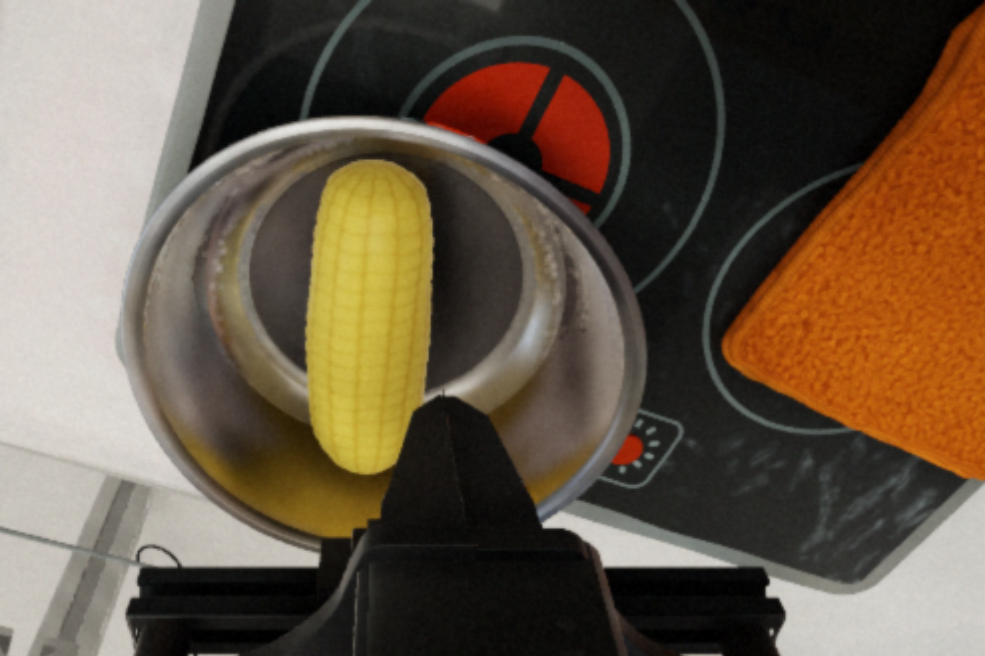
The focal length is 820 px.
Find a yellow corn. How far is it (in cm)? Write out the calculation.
Location: (377, 335)
Edge pixels: (307, 314), (430, 319)
Size in the image = sqrt((430 - 307)**2 + (319 - 314)**2) = 123 px
Physical size ~ 3.1 cm
Distance = focal length * physical size / size in the image = 820 * 3.1 / 123 = 20.7 cm
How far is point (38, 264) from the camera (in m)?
0.23
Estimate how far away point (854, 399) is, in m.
0.24
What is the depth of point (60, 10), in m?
0.19
